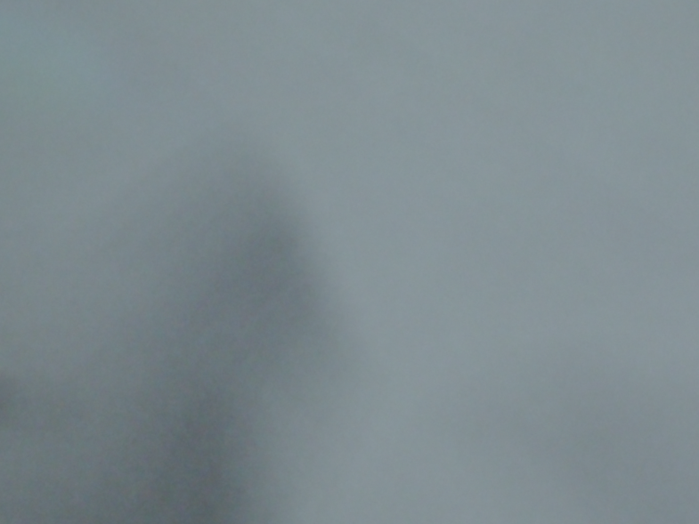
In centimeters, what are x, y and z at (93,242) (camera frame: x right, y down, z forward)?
(-5.2, -0.4, 16.0)

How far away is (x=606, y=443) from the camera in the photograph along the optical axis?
0.506 ft

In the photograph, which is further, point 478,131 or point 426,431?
point 478,131

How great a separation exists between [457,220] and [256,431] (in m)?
0.06

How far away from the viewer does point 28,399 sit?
148 mm

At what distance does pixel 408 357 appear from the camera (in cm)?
15.7

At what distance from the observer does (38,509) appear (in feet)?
0.47

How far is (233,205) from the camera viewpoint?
166 mm

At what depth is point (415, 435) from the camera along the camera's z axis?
152 mm

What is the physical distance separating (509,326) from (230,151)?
2.71 inches

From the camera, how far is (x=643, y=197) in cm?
17.4

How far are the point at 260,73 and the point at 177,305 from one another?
5.7 cm

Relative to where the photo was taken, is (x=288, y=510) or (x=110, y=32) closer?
(x=288, y=510)

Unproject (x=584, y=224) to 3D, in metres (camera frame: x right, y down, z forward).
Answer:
(0.050, -0.008, 0.170)

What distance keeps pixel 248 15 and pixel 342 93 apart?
0.03 metres

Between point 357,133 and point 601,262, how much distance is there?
58 millimetres

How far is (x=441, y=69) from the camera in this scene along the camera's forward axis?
18.1cm

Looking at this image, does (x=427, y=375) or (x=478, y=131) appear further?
(x=478, y=131)

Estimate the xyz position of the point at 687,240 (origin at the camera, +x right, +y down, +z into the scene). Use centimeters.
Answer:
(7.2, -0.5, 17.1)

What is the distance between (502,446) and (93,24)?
127mm

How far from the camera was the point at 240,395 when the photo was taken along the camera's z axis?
0.15m
